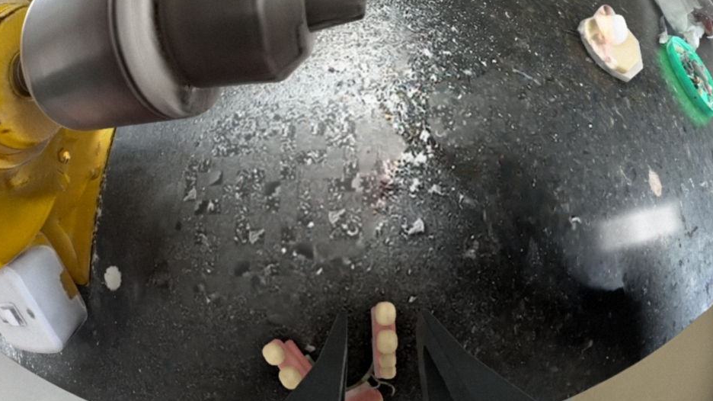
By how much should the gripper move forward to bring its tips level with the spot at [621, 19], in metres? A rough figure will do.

0.12 metres

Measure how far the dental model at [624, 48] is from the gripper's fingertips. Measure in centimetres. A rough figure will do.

29 centimetres

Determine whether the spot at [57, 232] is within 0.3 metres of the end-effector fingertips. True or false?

true

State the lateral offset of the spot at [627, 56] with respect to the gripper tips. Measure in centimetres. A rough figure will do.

22 centimetres to the right

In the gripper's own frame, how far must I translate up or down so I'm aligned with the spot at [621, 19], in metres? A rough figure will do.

0.16 metres up

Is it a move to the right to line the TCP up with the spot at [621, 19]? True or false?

true

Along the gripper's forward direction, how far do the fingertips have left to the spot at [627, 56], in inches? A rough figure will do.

5 inches

